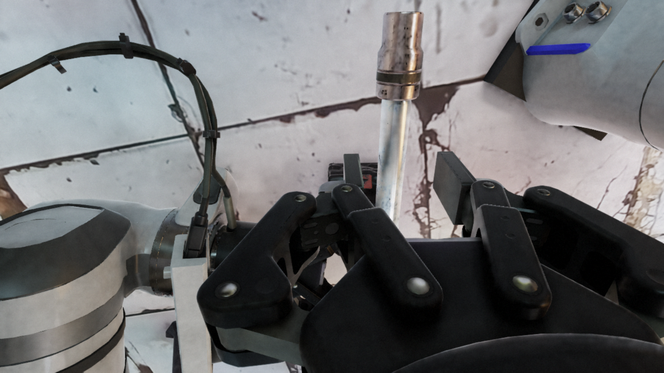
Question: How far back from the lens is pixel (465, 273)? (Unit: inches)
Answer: 3.4

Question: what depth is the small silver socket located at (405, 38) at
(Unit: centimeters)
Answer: 14.0

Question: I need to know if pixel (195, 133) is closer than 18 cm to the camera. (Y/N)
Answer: N.

